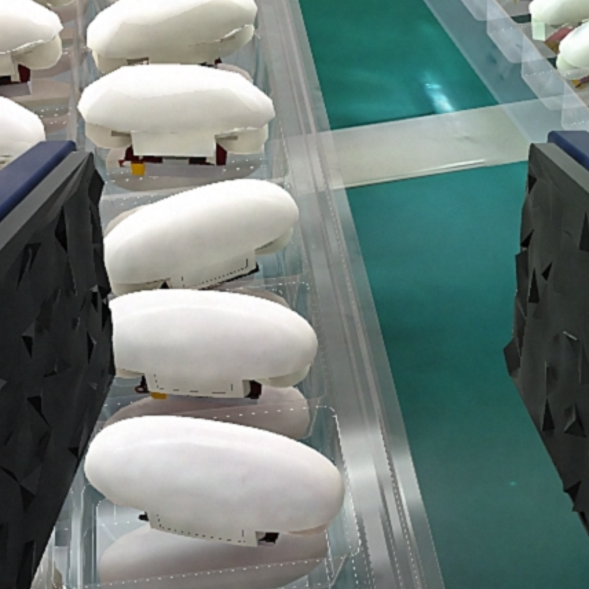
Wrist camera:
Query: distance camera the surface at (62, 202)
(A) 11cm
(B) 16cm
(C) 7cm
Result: (C) 7cm
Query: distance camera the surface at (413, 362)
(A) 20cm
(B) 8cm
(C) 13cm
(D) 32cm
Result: (D) 32cm
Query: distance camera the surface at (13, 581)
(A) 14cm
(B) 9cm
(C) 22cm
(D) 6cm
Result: (D) 6cm
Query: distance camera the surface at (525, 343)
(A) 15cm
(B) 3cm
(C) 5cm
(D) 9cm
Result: (D) 9cm
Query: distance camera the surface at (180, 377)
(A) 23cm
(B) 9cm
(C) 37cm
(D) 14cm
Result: (A) 23cm
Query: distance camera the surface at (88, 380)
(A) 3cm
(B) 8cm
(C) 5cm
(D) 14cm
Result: (B) 8cm
